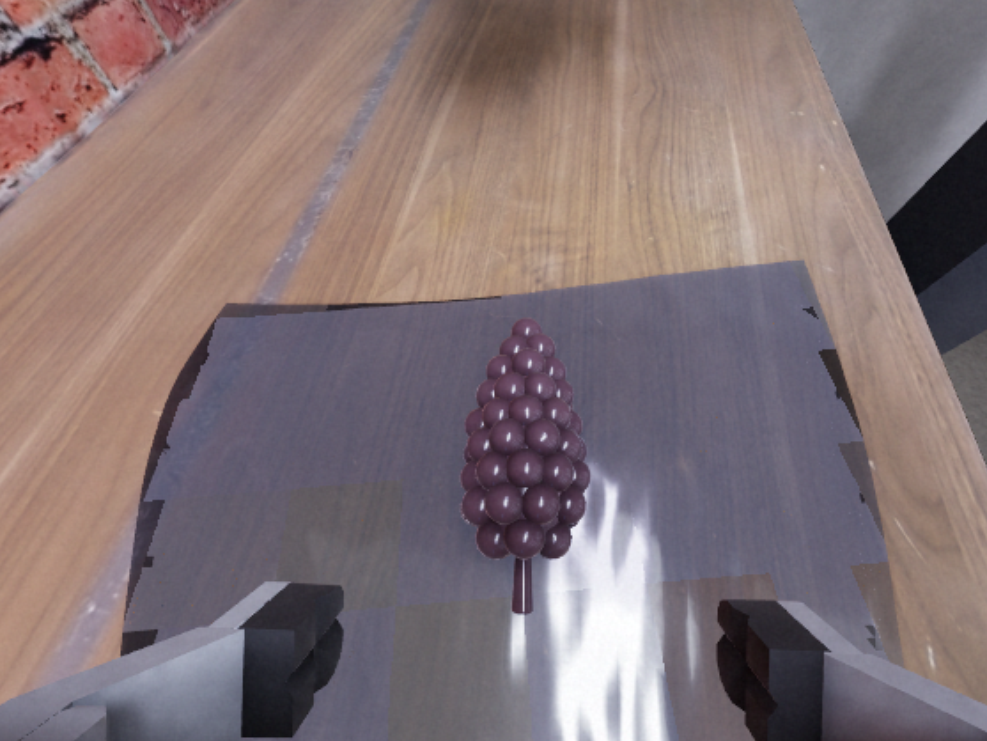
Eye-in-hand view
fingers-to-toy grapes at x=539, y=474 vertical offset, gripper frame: Up 0.008 m.
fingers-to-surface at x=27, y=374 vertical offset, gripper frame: Up 0.049 m.
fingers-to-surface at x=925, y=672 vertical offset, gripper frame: Down 0.087 m.
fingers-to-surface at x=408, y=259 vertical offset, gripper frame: Up 0.139 m.
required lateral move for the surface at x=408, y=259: Left.
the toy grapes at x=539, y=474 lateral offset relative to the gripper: Right 0.004 m.
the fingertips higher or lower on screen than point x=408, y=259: Lower.
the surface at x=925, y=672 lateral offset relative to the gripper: Right 0.183 m.
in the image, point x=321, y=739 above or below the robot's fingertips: Below.
